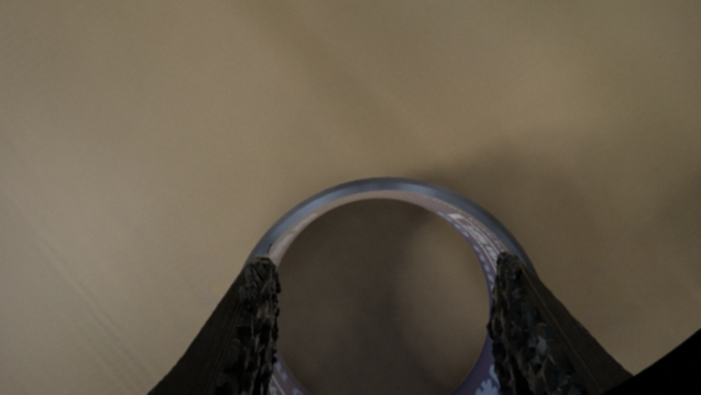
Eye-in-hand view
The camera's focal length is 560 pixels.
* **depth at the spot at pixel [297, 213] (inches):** 5.7
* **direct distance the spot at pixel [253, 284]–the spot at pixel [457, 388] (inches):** 4.7
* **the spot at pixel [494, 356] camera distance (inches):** 4.6
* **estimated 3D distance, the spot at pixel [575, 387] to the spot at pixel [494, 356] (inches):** 1.5
